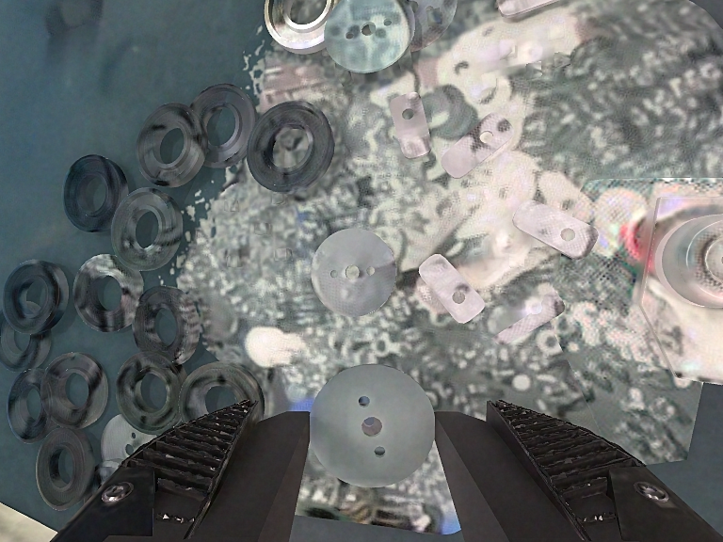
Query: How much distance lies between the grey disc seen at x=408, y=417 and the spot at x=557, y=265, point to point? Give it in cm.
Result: ~9.3 cm.
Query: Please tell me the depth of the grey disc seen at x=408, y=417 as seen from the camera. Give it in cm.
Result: ~12.4 cm.
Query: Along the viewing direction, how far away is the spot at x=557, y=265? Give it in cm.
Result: ~15.5 cm.
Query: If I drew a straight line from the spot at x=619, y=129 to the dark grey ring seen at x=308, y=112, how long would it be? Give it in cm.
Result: ~14.1 cm.
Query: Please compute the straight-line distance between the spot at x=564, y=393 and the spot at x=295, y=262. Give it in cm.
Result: ~14.1 cm.
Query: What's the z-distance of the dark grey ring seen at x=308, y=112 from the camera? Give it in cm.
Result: ~18.0 cm.
